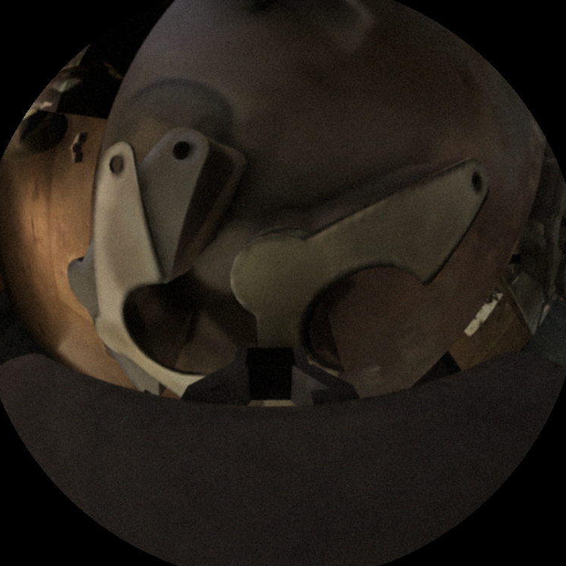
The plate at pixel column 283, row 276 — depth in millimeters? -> 79
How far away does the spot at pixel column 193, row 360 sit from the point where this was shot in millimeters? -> 212
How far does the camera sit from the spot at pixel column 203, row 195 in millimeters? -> 79
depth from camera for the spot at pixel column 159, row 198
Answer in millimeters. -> 68
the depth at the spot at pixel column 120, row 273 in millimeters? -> 81
